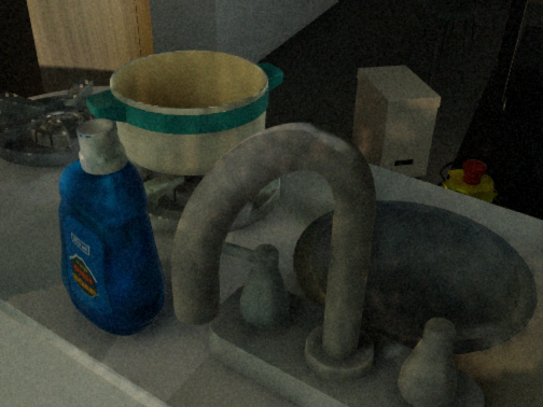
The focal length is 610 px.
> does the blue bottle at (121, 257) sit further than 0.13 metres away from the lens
Yes.
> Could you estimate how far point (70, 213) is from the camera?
0.331 metres.
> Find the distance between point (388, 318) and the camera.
0.474 metres.
